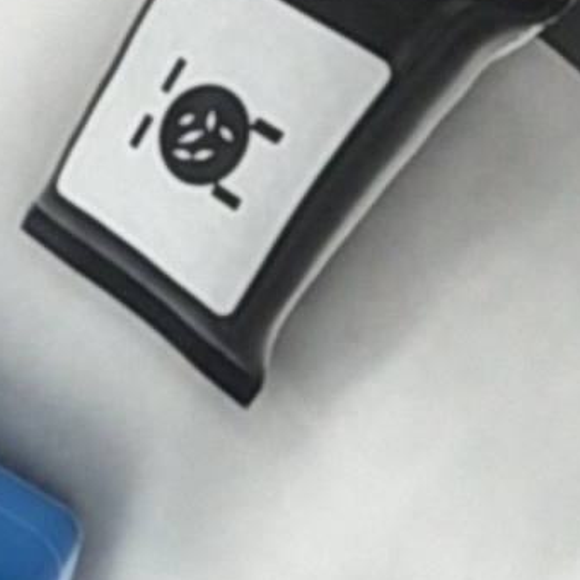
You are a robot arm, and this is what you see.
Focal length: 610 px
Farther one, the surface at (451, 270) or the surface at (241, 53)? the surface at (451, 270)
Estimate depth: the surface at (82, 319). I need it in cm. 18.0 centimeters
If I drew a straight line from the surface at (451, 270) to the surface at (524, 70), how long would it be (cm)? 5.6 centimeters
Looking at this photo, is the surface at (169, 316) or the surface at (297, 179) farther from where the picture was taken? the surface at (169, 316)
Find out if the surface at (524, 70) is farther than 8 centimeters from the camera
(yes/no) yes
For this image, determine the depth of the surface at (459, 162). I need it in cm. 15.1 centimeters
